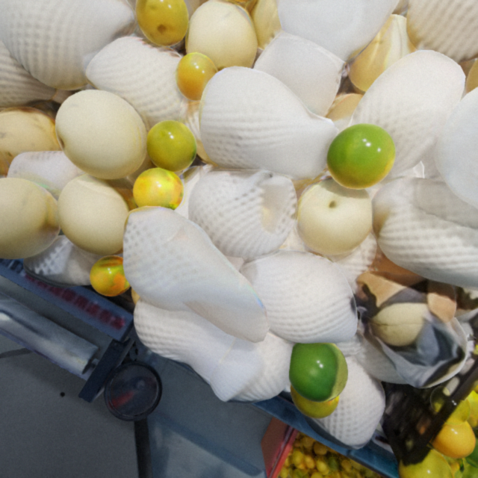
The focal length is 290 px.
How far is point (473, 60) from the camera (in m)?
0.285
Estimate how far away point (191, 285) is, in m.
0.223
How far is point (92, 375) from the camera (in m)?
0.408
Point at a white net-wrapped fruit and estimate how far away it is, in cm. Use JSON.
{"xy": [282, 143], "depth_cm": 24.2}
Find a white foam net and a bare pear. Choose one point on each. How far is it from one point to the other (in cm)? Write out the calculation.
White foam net: pixel (181, 253), depth ≈ 22.8 cm
Bare pear: pixel (98, 116), depth ≈ 24.7 cm
Gap in the image plane ≈ 14.0 cm
Depth gap = 24.7 - 22.8 = 1.9 cm
Straight-line distance = √(gap in the image plane² + depth gap²) = √(14.0² + 1.9²) = 14.1 cm
